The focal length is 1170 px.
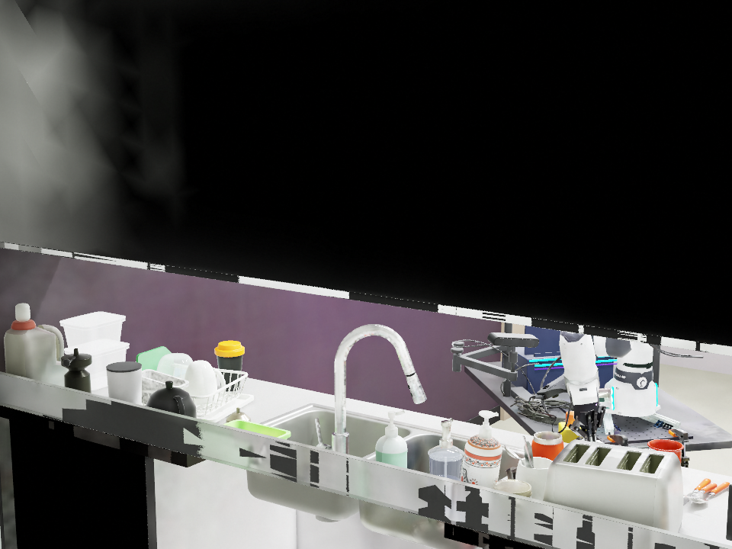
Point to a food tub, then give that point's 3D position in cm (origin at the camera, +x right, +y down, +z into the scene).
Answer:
(81, 330), at (-90.4, 17.8, 374.6)

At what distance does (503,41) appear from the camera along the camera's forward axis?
8.039 ft

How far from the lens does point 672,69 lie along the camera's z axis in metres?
2.25

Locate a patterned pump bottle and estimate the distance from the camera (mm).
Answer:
(475, 460), 2704 mm

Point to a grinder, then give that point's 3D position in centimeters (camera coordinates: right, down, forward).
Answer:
(75, 379), at (-87.9, 31.7, 356.6)

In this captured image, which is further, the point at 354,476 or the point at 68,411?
the point at 68,411

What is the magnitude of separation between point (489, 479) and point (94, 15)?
1602 mm

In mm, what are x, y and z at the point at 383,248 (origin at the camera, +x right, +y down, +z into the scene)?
(40, -59, 2713)

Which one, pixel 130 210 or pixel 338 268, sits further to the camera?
pixel 130 210

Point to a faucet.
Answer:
[409, 372]

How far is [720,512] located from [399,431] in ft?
3.26

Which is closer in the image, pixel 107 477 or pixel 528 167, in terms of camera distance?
pixel 528 167

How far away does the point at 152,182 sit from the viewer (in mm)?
3115

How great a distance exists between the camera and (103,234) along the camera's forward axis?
10.684ft

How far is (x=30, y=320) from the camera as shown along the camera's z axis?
3.64 m

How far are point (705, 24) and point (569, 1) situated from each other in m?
0.29

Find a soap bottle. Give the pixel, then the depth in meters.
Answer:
(390, 453), 2.905 meters

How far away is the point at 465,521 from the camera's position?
8.844 ft

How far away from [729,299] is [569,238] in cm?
35.1

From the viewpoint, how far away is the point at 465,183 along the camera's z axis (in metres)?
2.56

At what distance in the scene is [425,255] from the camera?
104.24 inches

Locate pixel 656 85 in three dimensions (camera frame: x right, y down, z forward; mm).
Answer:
(565, -367, 2272)
